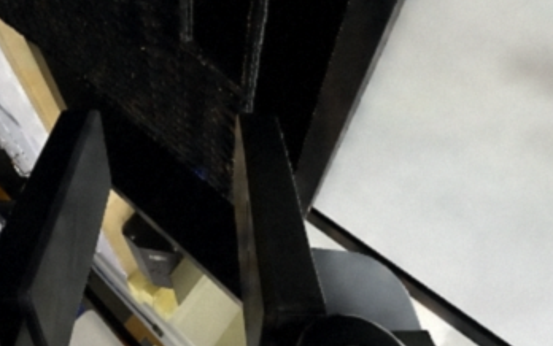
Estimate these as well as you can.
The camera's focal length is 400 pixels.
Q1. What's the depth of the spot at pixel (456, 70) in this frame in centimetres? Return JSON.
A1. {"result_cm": 15.6}

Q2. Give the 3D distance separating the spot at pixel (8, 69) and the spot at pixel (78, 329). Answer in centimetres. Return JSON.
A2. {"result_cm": 101.5}

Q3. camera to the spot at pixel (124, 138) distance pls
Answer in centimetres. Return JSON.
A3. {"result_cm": 68.0}

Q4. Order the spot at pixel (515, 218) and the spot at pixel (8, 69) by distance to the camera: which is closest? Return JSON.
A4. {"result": "spot at pixel (515, 218)"}

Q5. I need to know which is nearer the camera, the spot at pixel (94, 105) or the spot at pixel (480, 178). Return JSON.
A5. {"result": "spot at pixel (480, 178)"}

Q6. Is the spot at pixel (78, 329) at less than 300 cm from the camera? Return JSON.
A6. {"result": true}

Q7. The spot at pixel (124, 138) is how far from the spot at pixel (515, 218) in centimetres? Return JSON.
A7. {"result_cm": 61.4}

